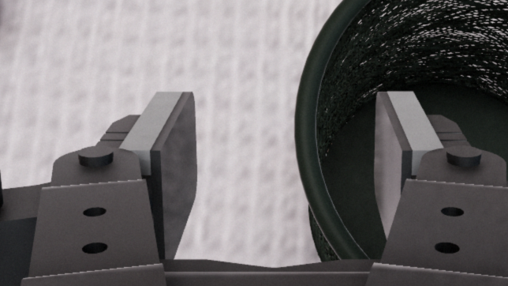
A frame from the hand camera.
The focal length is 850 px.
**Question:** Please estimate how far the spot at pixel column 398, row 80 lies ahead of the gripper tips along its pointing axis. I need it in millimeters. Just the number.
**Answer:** 109

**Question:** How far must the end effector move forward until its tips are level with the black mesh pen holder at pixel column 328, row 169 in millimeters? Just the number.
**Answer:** 101

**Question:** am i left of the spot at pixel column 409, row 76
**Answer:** Yep.

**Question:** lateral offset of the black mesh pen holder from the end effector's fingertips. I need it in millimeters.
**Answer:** right 12

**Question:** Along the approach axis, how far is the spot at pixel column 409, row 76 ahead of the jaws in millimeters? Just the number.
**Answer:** 108

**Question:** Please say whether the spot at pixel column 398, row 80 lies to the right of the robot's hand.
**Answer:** Yep.

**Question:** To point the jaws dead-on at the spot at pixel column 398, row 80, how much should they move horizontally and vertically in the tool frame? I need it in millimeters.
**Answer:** right 35, then down 15

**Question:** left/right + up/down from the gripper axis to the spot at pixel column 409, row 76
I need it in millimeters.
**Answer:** right 38, then down 14

